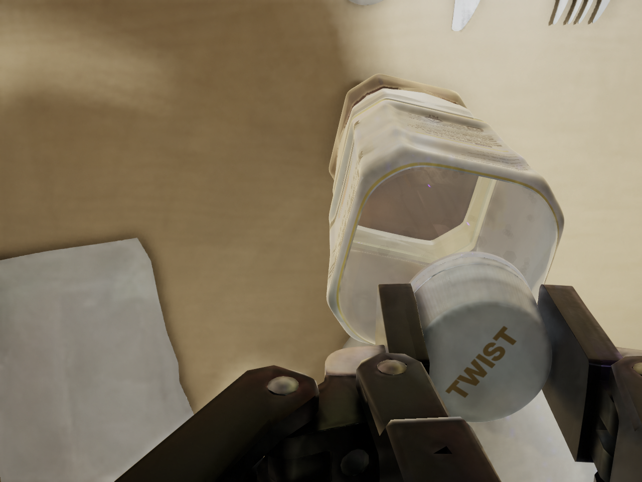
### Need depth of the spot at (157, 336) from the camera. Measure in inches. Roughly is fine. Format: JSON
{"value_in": 17}

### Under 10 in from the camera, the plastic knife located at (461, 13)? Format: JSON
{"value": false}

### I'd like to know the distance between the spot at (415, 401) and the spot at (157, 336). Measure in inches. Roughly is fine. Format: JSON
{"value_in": 13}

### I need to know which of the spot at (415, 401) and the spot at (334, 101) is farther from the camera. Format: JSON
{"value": "spot at (334, 101)"}

